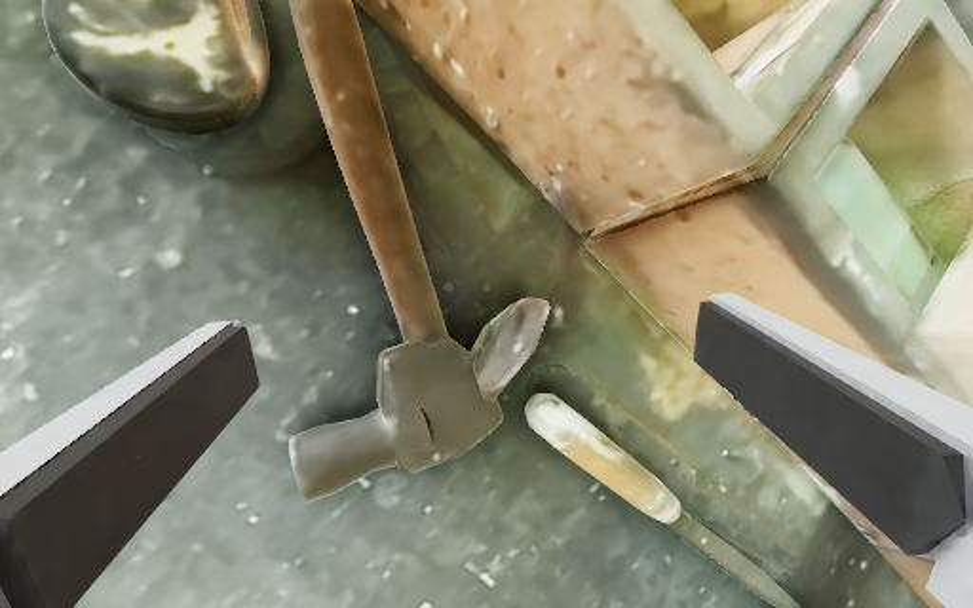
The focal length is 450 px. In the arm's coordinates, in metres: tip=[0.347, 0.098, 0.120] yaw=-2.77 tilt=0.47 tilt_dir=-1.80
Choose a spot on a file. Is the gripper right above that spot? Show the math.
File: pixel (584, 449)
Where the gripper would land: (403, 337)
Offset right in the picture ≈ 0.076 m
Offset up in the picture ≈ -0.054 m
Picture right, in the arm's axes = (cos(yaw), sin(yaw)) = (cos(-2.77), sin(-2.77)) = (-0.932, -0.363)
Picture up, in the arm's axes = (-sin(yaw), cos(yaw)) = (0.363, -0.932)
Move = offset right × picture right + offset up × picture up = 0.076 × (-0.932, -0.363) + (-0.054) × (0.363, -0.932) = (-0.090, 0.023) m
New position = tip + move = (0.347, 0.098) + (-0.090, 0.023) = (0.257, 0.121) m
Distance to move = √((-0.090)² + 0.023²) = 0.093 m
Lined up (within 0.02 m)? 0.093 ≥ 0.02, so no
